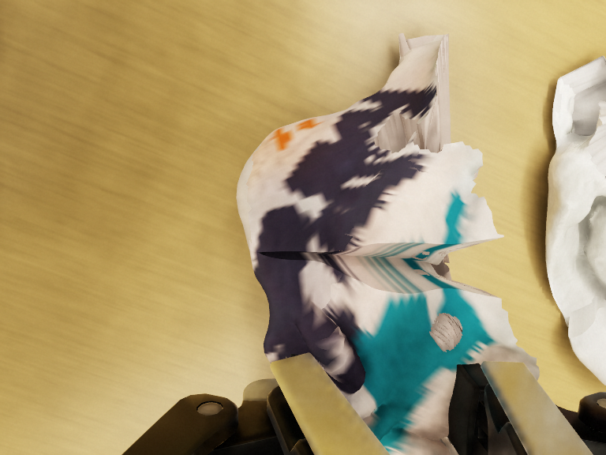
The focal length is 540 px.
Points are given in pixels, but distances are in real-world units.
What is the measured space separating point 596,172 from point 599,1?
78mm

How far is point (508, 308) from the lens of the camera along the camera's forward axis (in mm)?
256

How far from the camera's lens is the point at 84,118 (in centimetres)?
22.3

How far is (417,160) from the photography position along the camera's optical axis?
0.147m

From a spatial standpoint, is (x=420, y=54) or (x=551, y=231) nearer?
(x=420, y=54)

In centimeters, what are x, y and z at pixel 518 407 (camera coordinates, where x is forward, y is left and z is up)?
(10.2, -4.1, -3.4)

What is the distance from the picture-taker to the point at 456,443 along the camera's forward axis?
0.140m

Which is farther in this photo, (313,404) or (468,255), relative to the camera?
(468,255)

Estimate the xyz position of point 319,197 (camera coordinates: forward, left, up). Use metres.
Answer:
(0.163, -0.005, 0.009)

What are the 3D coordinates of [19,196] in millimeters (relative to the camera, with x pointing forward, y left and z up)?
(226, 120, 13)

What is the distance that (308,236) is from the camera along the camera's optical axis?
0.159 metres

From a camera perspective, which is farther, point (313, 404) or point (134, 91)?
point (134, 91)

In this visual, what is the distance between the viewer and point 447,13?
0.749 ft

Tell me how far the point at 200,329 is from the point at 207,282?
23mm

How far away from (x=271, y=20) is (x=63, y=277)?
0.142 metres

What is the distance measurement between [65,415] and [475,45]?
247mm

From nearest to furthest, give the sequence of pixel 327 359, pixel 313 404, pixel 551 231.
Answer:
pixel 313 404, pixel 327 359, pixel 551 231

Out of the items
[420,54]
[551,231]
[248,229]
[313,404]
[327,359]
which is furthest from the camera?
[551,231]

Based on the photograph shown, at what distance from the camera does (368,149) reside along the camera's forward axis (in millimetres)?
168

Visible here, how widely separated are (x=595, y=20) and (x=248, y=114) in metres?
0.157

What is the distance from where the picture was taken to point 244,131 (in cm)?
23.0

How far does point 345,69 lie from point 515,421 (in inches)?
6.61

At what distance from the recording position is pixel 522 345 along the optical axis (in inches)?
10.24
